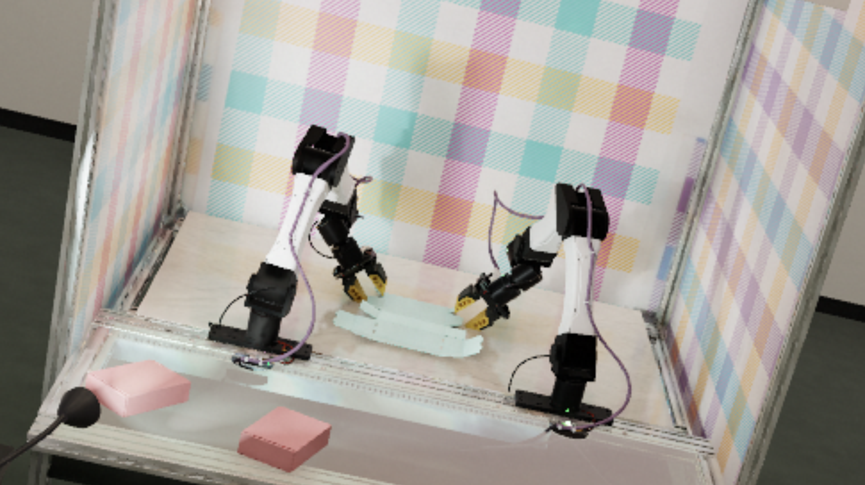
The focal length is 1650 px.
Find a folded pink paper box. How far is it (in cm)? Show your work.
Pixel: (296, 441)
Opposite edges: (249, 426), (317, 451)
Apparent size = √((317 - 249)² + (451 - 426)²) = 72 px
Physical size ≈ 12.3 cm
Distance from the camera = focal length · physical size / apparent size = 1650 · 12.3 / 72 = 281.9 cm
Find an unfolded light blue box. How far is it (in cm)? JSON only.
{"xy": [414, 332], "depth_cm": 351.4}
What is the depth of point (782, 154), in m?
3.29
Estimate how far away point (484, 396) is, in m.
3.30
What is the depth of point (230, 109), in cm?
381.6
